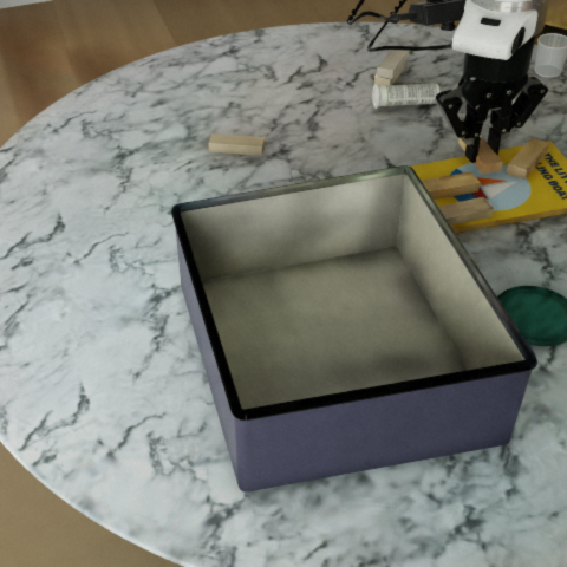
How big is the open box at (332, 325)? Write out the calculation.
Real size ≈ 28.1 cm
Edges: (199, 350), (495, 296)
Size in the image = √((495 - 199)² + (350 - 296)²) = 301 px
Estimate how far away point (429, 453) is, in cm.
81.4
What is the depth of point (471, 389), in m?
0.760
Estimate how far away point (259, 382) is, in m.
0.902
